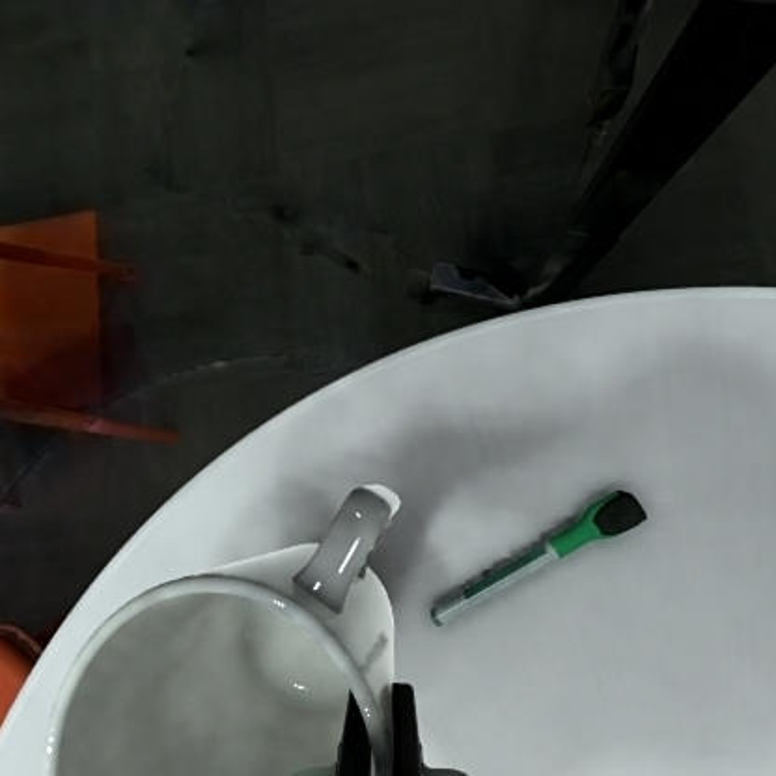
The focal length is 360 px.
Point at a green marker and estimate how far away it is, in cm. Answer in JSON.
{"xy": [485, 584], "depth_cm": 18.9}
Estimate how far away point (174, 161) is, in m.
1.10
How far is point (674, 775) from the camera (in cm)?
18.0
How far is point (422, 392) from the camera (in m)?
0.21
